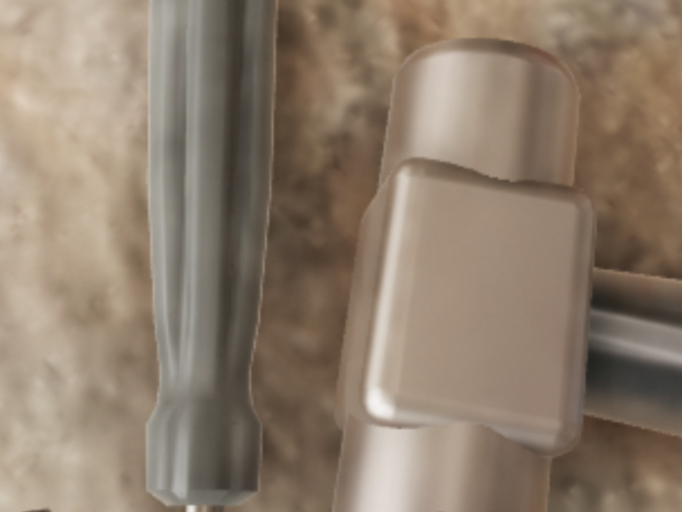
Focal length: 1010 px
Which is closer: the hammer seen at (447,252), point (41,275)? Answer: the hammer seen at (447,252)
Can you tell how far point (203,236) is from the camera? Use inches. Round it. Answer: 6 inches
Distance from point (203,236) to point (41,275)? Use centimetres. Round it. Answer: 3 centimetres
